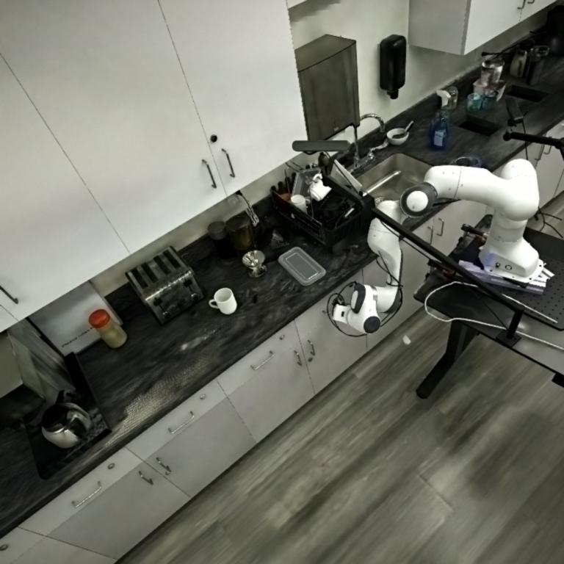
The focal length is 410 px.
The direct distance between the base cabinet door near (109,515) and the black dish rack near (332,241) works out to one hundred forty-five centimetres.
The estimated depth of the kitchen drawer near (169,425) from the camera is one hundred fifty-eight centimetres.
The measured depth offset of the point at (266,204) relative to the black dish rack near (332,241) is thirty centimetres.
